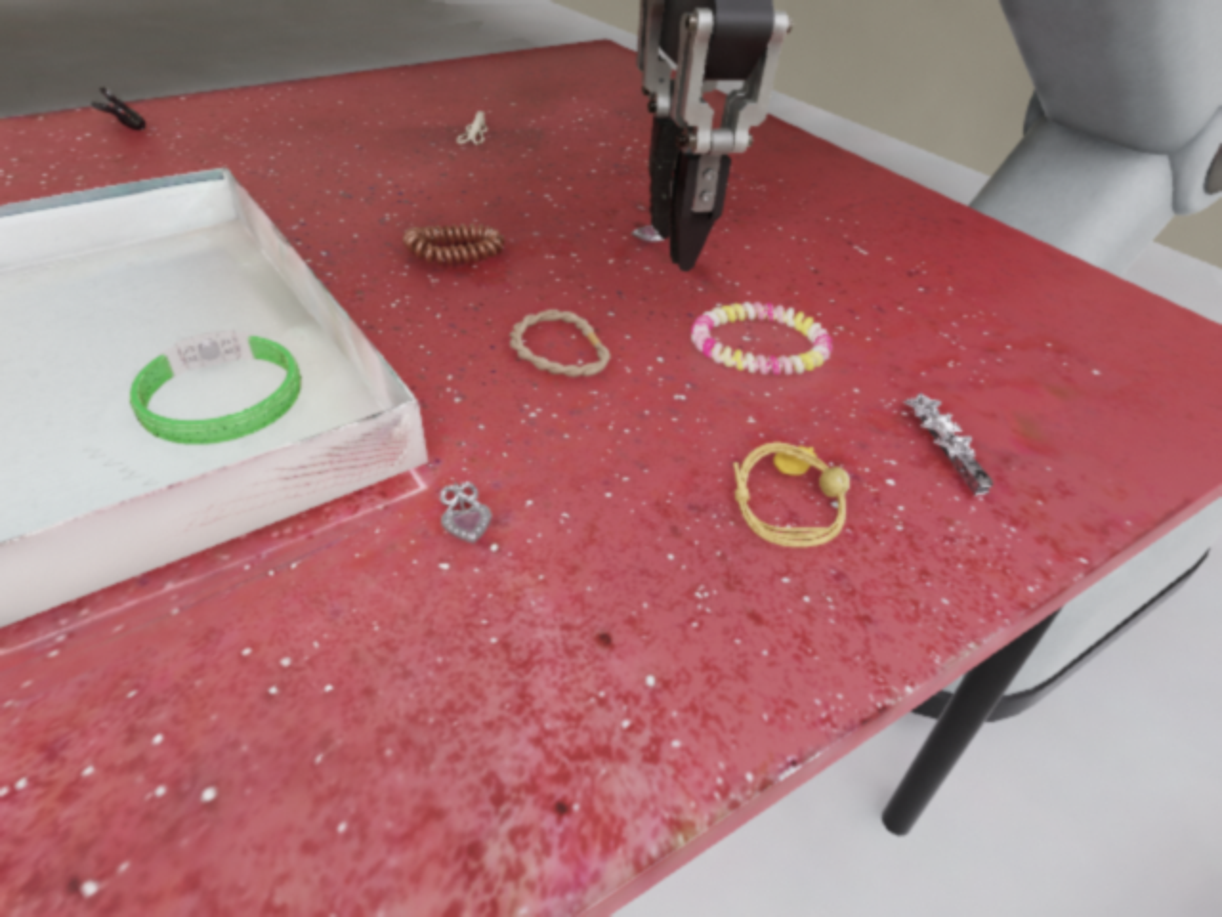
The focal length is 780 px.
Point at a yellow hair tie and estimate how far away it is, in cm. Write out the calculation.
Pixel: (831, 484)
Edge pixels: (735, 494), (843, 494)
Size in the image = 843 - 735 = 108 px
True size ~ 4.8 cm
Depth = focal length * true size / size in the image = 780 * 4.8 / 108 = 34.7 cm
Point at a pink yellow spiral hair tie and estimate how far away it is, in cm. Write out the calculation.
Pixel: (823, 346)
Edge pixels: (691, 326), (832, 350)
Size in the image = sqrt((832 - 691)**2 + (350 - 326)**2) = 143 px
True size ~ 7.8 cm
Depth = focal length * true size / size in the image = 780 * 7.8 / 143 = 42.5 cm
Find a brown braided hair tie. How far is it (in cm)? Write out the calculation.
Pixel: (596, 367)
Edge pixels: (509, 337), (607, 347)
Size in the image = sqrt((607 - 509)**2 + (347 - 337)**2) = 99 px
True size ~ 5.4 cm
Depth = focal length * true size / size in the image = 780 * 5.4 / 99 = 42.5 cm
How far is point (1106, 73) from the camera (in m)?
0.689
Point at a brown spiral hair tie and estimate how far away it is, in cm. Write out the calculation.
Pixel: (411, 237)
Edge pixels: (407, 248), (505, 241)
Size in the image = sqrt((505 - 407)**2 + (248 - 241)**2) = 98 px
True size ~ 6.4 cm
Depth = focal length * true size / size in the image = 780 * 6.4 / 98 = 50.9 cm
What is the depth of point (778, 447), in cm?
36.3
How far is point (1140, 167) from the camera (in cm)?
78.1
